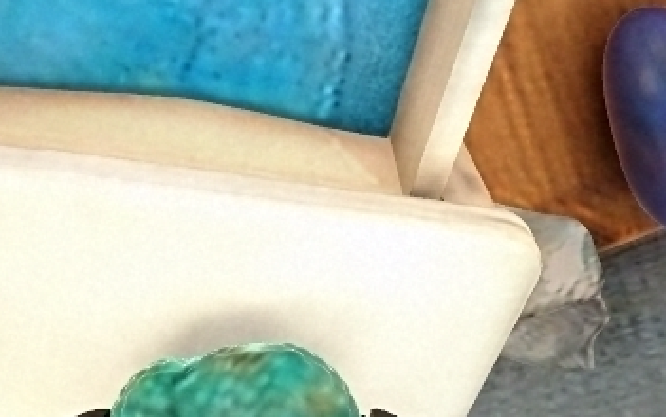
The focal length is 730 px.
- Measure the straight-line distance from the purple toy eggplant located at column 663, row 72 to point column 274, row 317. I need it in mm. Just the number.
= 128
- How far into the scene is the purple toy eggplant located at column 663, row 72, counting from the camera in mm? Just the number.
= 202
- Depth of point column 247, row 90 from the viewer in mm? Just the number.
= 164
- Which one is more distant from the lens: point column 293, row 163 or point column 312, row 224?
= point column 293, row 163
